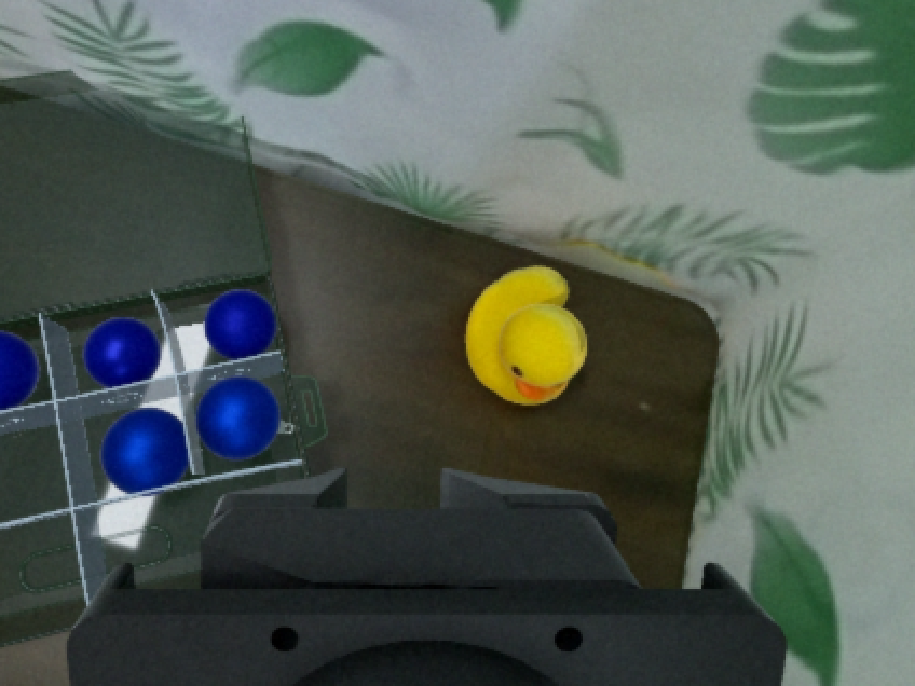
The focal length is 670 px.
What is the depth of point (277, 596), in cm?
9.7
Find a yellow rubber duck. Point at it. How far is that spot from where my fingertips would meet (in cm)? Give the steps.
Where the fingertips would meet: pixel (393, 489), depth ≈ 20.0 cm
Yellow rubber duck: pixel (499, 333), depth ≈ 46.2 cm
Forward = object depth - fingertip depth = 46.2 - 20.0 = 26.2 cm
Right of the fingertips ≈ 8.5 cm
Down from the fingertips ≈ -3.9 cm
Total distance = √(forward² + right² + down²) = √(26.2² + 8.5² + (-3.9)²) = 27.8 cm
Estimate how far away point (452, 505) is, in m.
0.176
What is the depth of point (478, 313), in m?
0.476
